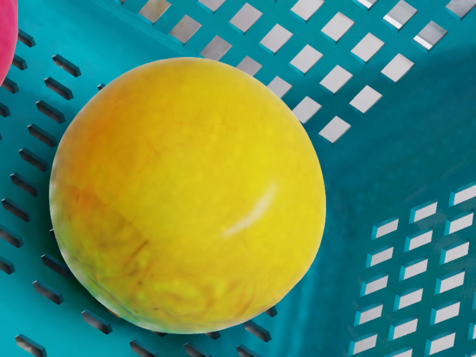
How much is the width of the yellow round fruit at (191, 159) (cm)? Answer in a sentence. A gripper closing on the yellow round fruit at (191, 159) needs an opening of about 6.8 centimetres.
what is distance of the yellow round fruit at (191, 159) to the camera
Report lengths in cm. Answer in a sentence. The picture puts the yellow round fruit at (191, 159) at a depth of 56.6 centimetres.
